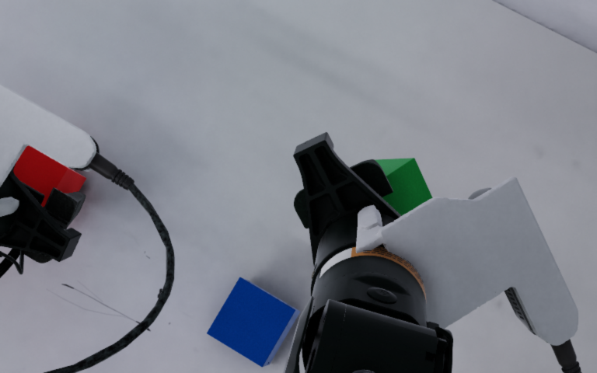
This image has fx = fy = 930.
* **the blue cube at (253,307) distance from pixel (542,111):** 0.282 meters
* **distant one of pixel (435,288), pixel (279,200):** pixel (279,200)
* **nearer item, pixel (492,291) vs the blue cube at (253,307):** pixel (492,291)
